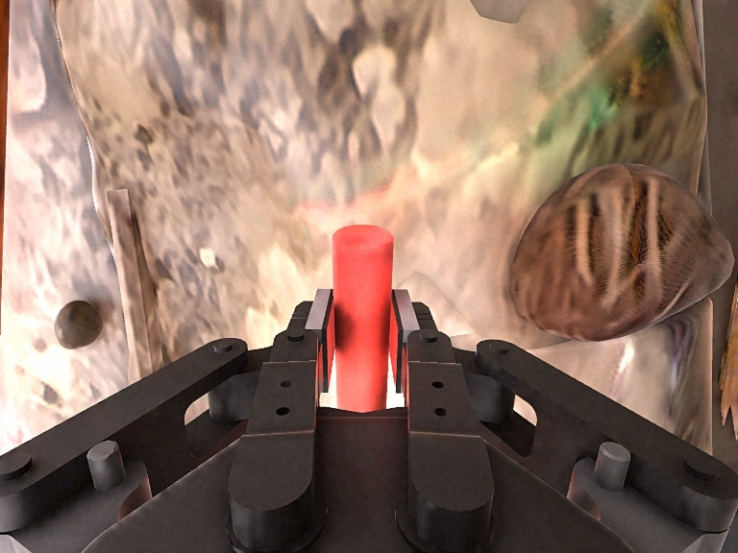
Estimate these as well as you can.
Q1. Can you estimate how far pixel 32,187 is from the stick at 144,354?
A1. around 319 mm

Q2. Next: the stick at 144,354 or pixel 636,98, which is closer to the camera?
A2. pixel 636,98

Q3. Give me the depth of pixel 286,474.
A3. around 62 mm

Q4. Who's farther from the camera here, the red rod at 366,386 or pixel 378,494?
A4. the red rod at 366,386

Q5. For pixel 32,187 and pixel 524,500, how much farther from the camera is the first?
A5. around 576 mm

